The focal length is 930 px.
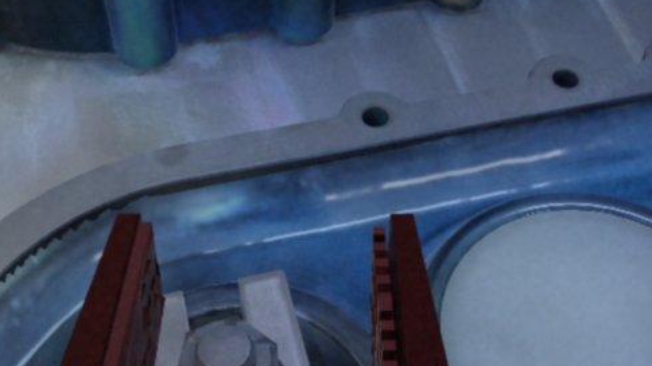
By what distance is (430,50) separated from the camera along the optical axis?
1.335 feet

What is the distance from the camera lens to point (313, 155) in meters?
0.312

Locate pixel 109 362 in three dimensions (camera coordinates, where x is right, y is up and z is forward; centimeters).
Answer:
(-3.0, -2.5, 13.1)

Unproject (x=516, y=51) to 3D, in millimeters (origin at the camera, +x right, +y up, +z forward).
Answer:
(83, 57, 407)

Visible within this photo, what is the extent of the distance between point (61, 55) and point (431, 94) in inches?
6.28

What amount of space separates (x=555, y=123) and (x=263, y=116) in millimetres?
117

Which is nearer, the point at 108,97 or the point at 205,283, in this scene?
the point at 205,283

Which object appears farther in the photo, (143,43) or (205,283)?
(143,43)

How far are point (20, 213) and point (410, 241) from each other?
17.9cm

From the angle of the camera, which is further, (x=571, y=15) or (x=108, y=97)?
(x=571, y=15)

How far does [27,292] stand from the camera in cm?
29.3

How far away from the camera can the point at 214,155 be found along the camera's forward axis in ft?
1.018

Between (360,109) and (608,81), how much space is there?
0.298 ft

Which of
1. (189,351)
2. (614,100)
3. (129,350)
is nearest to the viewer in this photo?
(129,350)

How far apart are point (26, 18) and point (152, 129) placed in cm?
7.4

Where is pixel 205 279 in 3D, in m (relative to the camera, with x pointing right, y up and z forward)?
(-0.040, -0.032, 0.309)

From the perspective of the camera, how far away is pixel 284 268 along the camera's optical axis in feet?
1.025

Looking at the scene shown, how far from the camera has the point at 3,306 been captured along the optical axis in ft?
0.941

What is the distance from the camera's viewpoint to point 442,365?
13.0 centimetres

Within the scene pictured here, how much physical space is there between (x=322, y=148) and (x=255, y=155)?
23mm

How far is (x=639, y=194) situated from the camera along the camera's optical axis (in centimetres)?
33.5

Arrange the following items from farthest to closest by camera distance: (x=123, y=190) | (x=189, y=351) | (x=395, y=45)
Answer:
(x=395, y=45)
(x=123, y=190)
(x=189, y=351)

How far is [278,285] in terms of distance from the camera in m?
0.266
